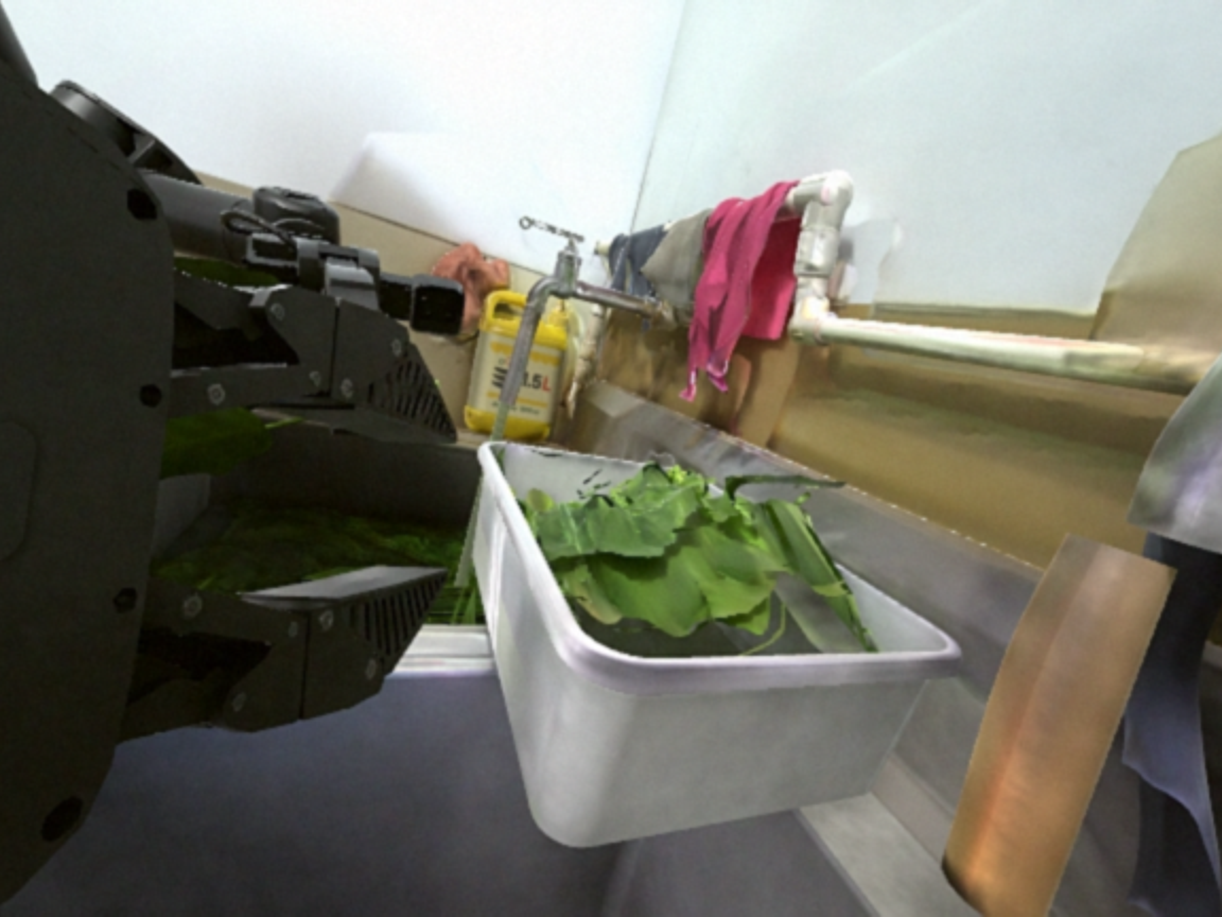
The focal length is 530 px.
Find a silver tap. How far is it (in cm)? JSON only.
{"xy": [626, 302], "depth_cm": 62.3}
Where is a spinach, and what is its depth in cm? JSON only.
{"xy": [679, 531], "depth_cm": 30.7}
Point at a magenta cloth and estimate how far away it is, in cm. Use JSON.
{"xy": [743, 262], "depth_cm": 49.4}
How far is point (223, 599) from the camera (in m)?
0.093
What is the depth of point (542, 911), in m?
0.375
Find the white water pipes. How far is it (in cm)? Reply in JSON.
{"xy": [962, 347], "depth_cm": 31.3}
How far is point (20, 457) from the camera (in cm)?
5.1
